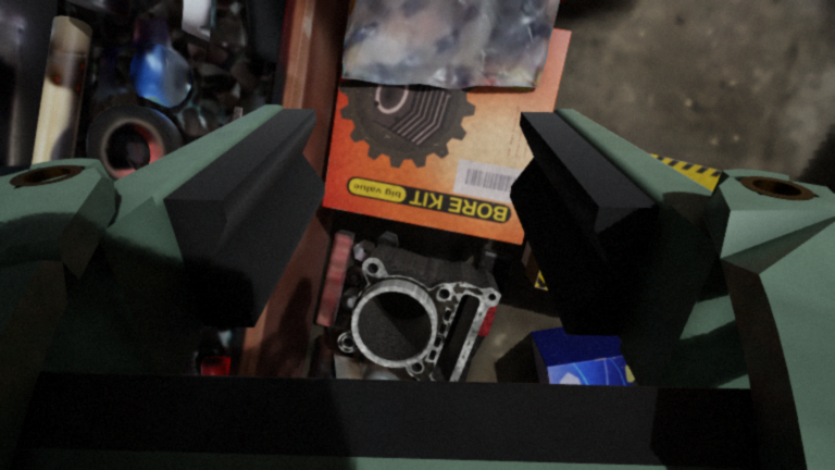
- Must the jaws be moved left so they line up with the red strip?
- Yes
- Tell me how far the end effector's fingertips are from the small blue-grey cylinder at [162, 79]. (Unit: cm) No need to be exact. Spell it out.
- Twenty-seven centimetres
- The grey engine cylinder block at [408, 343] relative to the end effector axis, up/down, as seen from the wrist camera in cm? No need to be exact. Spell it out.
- Twenty-four centimetres down
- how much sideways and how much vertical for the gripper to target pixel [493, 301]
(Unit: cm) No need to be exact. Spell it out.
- Six centimetres right, then nineteen centimetres down
